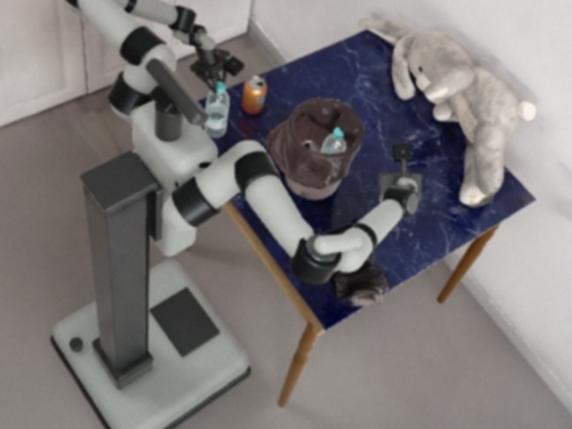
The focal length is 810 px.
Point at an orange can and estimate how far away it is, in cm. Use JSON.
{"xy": [256, 87], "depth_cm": 240.3}
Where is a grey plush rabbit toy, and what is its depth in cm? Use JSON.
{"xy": [474, 92], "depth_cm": 243.6}
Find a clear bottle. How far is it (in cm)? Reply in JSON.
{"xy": [217, 126], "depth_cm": 235.5}
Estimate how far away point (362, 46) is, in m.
2.729
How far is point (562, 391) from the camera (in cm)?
290.5
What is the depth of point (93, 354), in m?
2.562
